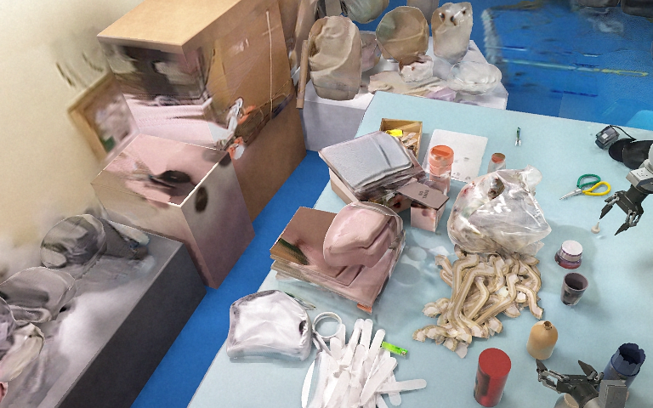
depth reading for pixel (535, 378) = 1.42 meters.
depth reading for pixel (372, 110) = 2.39 meters.
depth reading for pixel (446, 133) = 2.21 meters.
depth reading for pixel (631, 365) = 1.23 meters.
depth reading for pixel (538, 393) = 1.39 meters.
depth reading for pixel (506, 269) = 1.65 meters.
